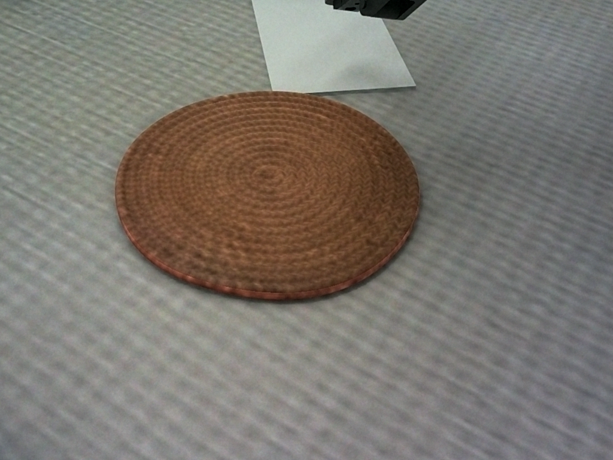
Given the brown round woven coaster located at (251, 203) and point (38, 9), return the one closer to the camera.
The brown round woven coaster located at (251, 203)
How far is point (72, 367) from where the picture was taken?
266 mm
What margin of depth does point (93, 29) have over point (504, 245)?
128 mm
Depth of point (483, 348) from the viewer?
282 mm
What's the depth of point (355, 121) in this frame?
381 mm
